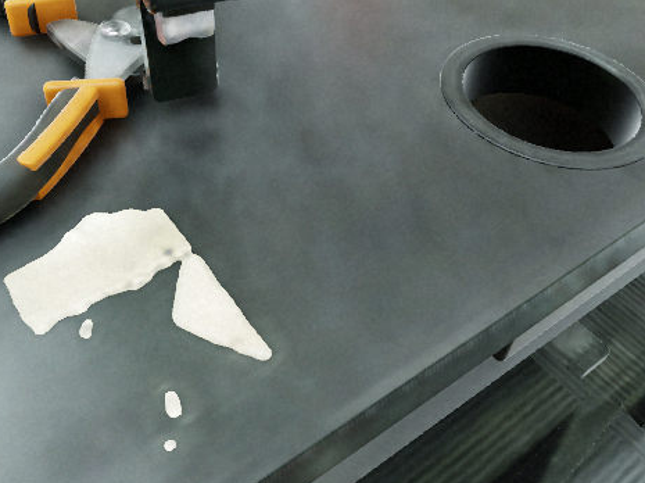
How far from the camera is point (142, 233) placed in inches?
7.99

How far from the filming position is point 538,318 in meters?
0.217

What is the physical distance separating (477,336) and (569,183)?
7.6cm

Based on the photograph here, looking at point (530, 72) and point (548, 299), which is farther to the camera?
point (530, 72)

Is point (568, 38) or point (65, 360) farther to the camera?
point (568, 38)

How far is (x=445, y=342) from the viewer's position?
0.186 meters

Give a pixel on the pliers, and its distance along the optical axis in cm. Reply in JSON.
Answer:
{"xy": [25, 171], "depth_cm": 19.7}

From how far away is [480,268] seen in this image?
0.671 feet

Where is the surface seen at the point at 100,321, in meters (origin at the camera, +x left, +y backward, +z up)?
(0.058, -0.182, -0.021)

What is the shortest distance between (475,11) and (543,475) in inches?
30.95

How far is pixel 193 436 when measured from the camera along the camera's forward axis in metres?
0.162

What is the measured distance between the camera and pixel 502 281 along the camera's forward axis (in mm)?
202

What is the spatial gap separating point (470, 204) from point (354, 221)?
0.039 m

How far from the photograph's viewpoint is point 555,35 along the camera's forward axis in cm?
30.1

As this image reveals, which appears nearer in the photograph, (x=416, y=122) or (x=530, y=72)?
(x=416, y=122)

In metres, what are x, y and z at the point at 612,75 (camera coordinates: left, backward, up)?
(-0.120, -0.283, 0.068)

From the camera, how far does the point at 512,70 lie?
301 millimetres

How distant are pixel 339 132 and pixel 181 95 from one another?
0.183 ft
